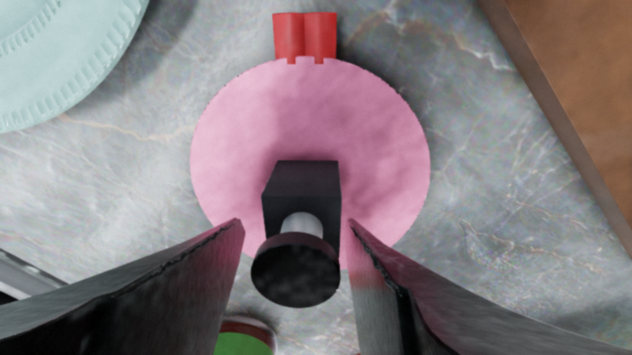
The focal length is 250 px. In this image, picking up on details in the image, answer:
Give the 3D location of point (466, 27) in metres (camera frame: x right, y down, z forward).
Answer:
(0.056, -0.056, 0.093)

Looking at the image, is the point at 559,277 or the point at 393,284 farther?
the point at 559,277

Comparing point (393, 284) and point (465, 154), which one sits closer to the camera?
point (393, 284)

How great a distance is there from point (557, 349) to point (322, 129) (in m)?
0.086

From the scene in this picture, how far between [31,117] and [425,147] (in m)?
0.151

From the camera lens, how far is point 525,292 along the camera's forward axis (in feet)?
0.497

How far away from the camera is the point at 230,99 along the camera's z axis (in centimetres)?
9.6

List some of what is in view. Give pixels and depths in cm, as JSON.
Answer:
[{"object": "drum lid", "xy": [289, 136], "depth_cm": 10.2}]

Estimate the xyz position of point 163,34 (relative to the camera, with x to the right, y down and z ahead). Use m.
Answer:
(-0.060, -0.056, 0.098)

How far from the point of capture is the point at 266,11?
0.093 metres

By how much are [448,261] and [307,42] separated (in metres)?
0.136

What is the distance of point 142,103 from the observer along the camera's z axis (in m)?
0.110

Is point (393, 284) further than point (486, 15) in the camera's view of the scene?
No

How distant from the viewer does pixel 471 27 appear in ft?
0.304

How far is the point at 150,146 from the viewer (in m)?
0.119

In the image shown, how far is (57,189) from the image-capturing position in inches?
5.20

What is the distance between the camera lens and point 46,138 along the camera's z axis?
0.391ft

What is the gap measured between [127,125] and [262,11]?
80 mm
